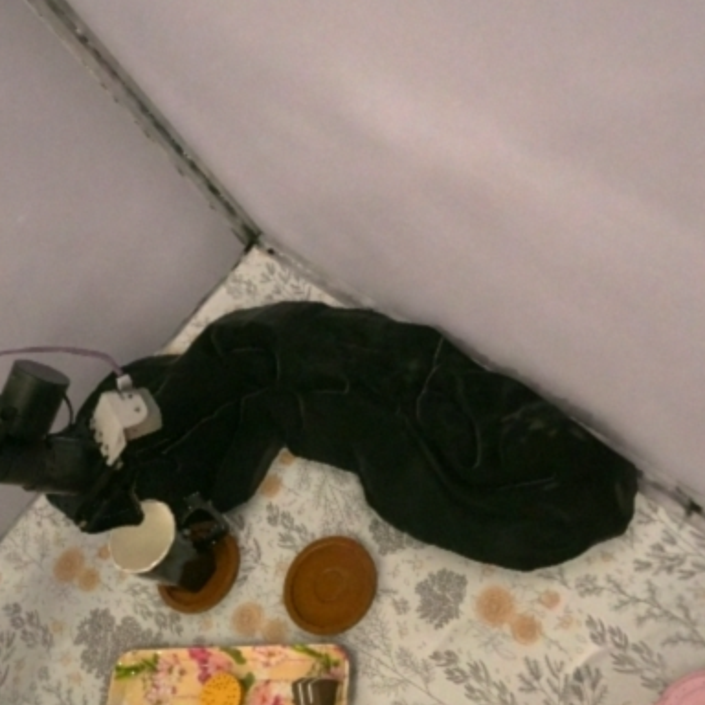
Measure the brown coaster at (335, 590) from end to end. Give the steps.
True size ~ 11.2 cm
Opposite edges: (293, 623), (366, 550)
Apparent size = sqrt((366 - 293)**2 + (623 - 550)**2) = 103 px
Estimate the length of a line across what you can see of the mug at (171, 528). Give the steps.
True size ~ 9.6 cm
Opposite edges: (151, 581), (183, 499)
Apparent size = sqrt((183 - 151)**2 + (581 - 499)**2) = 88 px
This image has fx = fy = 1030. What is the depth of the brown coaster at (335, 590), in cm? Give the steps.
Distance from the camera = focal length * true size / apparent size = 1030 * 11.2 / 103 = 112.0 cm
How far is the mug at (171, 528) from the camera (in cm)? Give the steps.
Distance from the camera = focal length * true size / apparent size = 1030 * 9.6 / 88 = 112.4 cm
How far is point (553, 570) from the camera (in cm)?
104.3
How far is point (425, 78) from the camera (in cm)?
64.9
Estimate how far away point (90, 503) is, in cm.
107.2
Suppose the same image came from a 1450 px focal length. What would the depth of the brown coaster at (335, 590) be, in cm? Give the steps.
Distance from the camera = focal length * true size / apparent size = 1450 * 11.2 / 103 = 157.7 cm
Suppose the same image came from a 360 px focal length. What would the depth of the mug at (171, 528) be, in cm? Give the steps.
Distance from the camera = focal length * true size / apparent size = 360 * 9.6 / 88 = 39.3 cm
